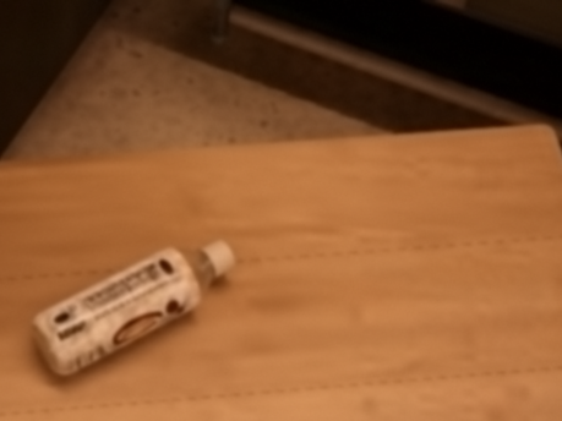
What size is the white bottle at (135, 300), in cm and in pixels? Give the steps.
Physical size ≈ 18.9 cm
Opposite edges: (39, 351), (211, 261)
Apparent size = sqrt((211 - 39)^2 + (351 - 261)^2) = 194 px
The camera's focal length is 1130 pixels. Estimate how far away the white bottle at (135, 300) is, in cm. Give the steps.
Depth = focal length * physical size / apparent size = 1130 * 18.9 / 194 = 110.1 cm
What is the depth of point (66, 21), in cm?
184.2
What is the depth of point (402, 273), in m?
1.166
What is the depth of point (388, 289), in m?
1.155
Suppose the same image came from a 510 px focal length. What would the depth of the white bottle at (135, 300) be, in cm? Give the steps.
Depth = focal length * physical size / apparent size = 510 * 18.9 / 194 = 49.7 cm
